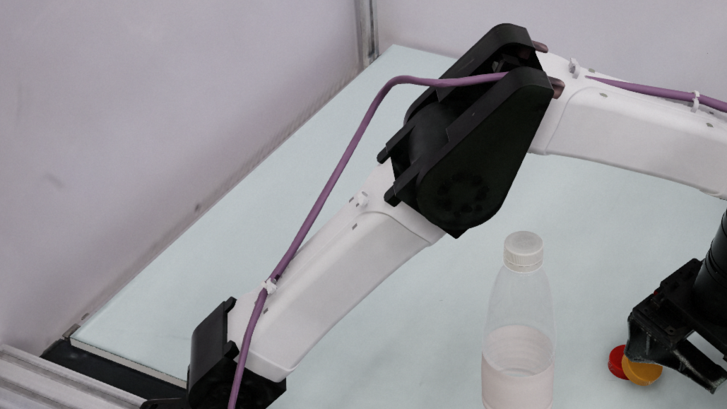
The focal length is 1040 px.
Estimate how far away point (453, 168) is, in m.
0.70
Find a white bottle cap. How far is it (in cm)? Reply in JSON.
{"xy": [528, 251], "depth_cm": 81.2}
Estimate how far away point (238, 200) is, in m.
1.26
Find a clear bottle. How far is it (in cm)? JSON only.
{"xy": [511, 299], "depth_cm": 83.4}
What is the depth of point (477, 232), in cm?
120.5
